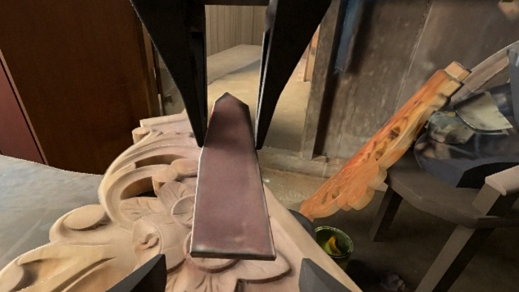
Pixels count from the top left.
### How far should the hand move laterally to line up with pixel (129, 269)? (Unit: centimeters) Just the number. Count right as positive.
-8.1

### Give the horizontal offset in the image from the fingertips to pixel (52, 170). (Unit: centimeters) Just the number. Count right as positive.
-25.1

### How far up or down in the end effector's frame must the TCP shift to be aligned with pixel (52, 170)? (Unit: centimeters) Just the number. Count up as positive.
-5.6

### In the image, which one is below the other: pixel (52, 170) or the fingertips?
the fingertips

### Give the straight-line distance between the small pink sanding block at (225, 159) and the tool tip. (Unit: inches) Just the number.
2.2

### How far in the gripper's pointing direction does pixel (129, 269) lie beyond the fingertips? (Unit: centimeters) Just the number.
7.2

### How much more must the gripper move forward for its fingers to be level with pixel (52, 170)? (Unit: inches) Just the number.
9.6

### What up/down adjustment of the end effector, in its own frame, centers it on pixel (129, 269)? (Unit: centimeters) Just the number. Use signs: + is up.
-6.8

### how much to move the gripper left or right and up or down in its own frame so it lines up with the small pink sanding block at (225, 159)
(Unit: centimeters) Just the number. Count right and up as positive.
[-0.5, 3.2]

